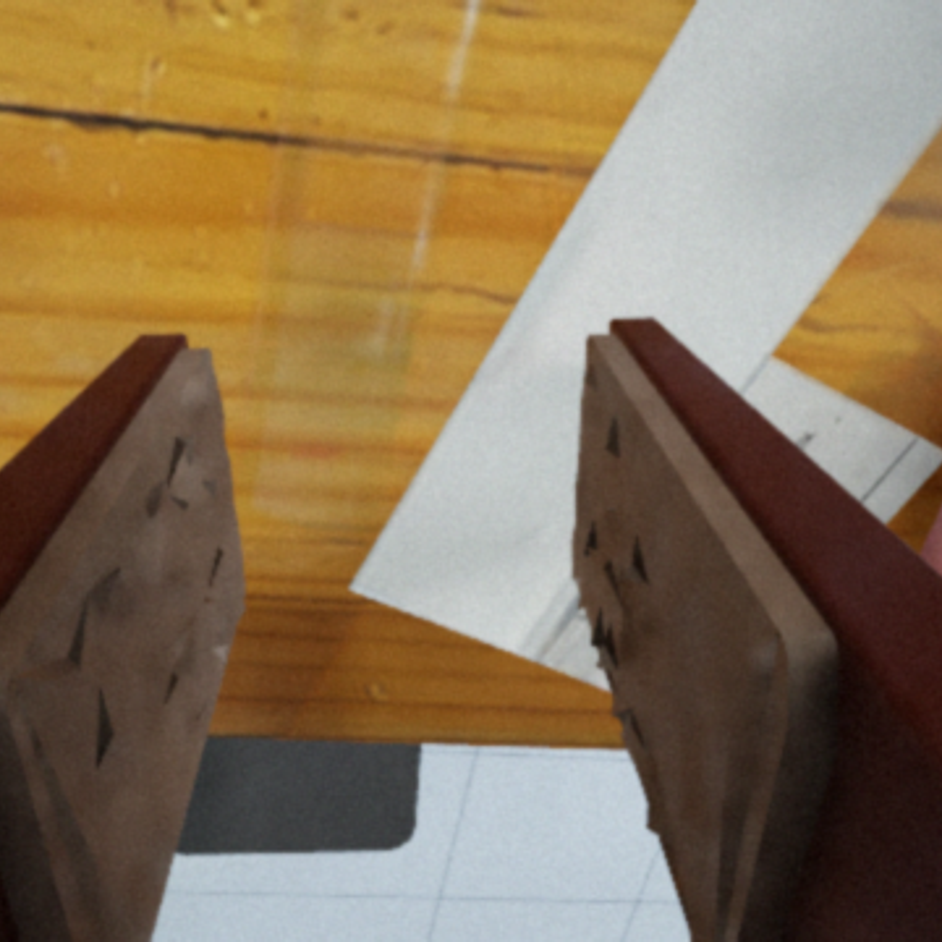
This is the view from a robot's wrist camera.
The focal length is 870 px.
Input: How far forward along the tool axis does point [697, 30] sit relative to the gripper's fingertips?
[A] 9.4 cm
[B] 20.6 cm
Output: A
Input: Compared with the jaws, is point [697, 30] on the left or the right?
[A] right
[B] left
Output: A
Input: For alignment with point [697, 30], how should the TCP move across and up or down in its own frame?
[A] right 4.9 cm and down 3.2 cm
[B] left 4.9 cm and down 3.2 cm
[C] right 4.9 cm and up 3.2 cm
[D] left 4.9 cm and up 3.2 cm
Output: C
